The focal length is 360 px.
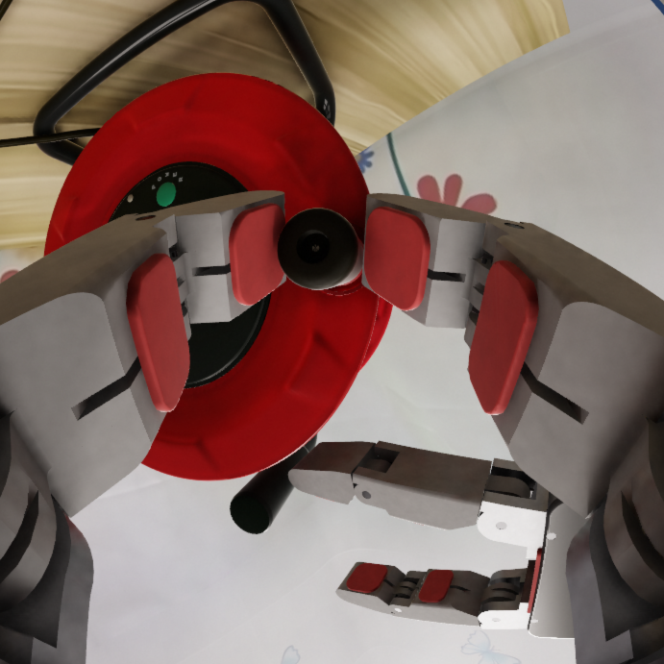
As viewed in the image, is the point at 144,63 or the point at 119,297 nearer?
the point at 119,297

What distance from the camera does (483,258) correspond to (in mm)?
92

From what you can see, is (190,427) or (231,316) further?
(190,427)

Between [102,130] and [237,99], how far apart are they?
0.106 metres

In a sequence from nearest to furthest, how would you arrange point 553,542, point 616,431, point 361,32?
1. point 616,431
2. point 553,542
3. point 361,32

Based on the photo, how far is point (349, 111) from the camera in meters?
0.338

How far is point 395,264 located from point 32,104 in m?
0.298

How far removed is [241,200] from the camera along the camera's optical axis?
0.109 meters

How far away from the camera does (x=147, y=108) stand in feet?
0.546

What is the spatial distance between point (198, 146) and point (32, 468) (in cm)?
18.8

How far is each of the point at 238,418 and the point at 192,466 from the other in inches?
1.80

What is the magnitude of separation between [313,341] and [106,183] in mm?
173

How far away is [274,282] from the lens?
0.406ft

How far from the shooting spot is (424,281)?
10.2cm

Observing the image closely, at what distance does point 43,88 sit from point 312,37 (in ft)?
0.704

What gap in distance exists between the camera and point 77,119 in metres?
0.208

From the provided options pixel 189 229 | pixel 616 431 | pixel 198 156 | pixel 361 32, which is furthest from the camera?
pixel 361 32

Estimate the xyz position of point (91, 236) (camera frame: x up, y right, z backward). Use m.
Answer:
(0.022, -0.056, -0.068)

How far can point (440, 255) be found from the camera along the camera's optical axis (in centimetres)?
9.7

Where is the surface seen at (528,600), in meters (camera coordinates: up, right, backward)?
(-0.166, 0.122, -0.153)

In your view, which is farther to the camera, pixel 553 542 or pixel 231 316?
pixel 553 542

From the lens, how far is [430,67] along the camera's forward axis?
28.1 centimetres

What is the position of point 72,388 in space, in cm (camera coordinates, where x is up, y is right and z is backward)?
(-0.9, -4.0, -4.4)
